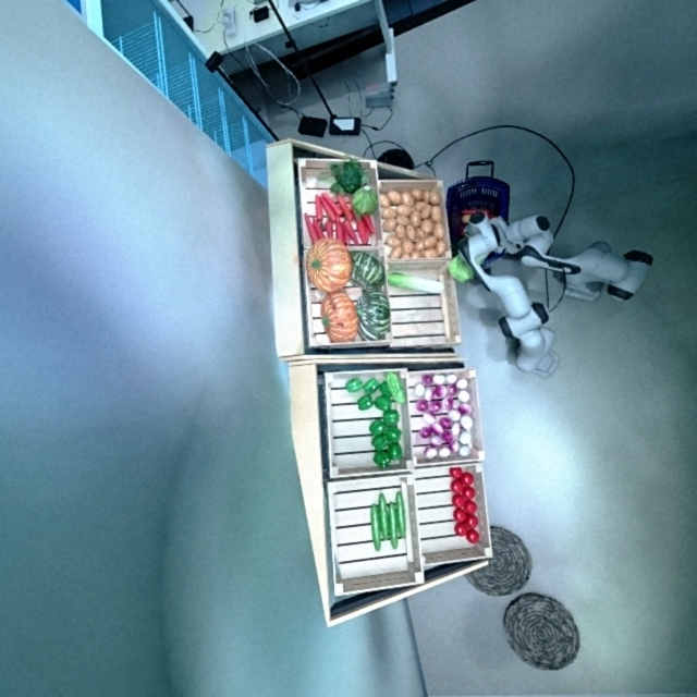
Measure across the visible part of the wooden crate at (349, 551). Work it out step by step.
Actual size ≈ 38.4 cm
Edges: (329, 536), (419, 529)
Apparent size = sqrt((419 - 329)^2 + (536 - 529)^2) = 90 px
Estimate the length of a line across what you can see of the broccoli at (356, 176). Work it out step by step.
Actual size ≈ 17.8 cm
Edges: (334, 176), (370, 176)
Apparent size = 370 - 334 = 36 px
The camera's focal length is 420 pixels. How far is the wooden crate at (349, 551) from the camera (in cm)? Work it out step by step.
Distance = focal length * actual size / apparent size = 420 * 38.4 / 90 = 179.2 cm
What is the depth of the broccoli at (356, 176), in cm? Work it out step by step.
Distance = focal length * actual size / apparent size = 420 * 17.8 / 36 = 207.7 cm
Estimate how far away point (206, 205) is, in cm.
152.5
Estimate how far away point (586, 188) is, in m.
2.466
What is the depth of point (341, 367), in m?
1.804
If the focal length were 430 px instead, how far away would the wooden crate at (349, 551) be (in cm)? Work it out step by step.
Distance = focal length * actual size / apparent size = 430 * 38.4 / 90 = 183.5 cm
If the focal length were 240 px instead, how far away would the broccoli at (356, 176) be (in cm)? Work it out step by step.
Distance = focal length * actual size / apparent size = 240 * 17.8 / 36 = 118.7 cm
